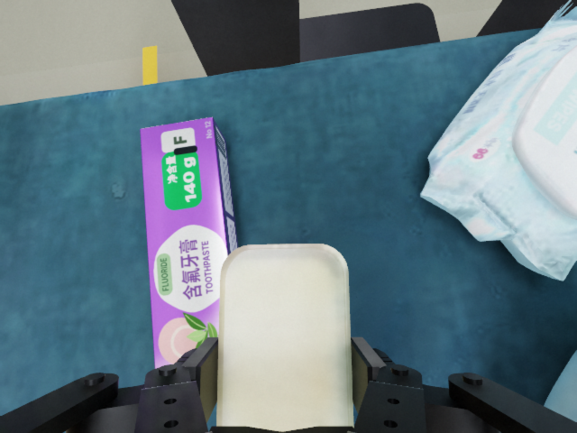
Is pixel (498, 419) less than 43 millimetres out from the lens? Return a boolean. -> false
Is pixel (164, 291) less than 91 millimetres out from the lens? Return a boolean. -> false
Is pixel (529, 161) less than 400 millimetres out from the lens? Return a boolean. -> true
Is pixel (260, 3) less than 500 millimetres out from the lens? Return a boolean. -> true
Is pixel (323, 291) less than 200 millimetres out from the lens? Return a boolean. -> true
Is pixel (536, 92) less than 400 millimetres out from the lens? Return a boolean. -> true
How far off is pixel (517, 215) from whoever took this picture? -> 202 millimetres
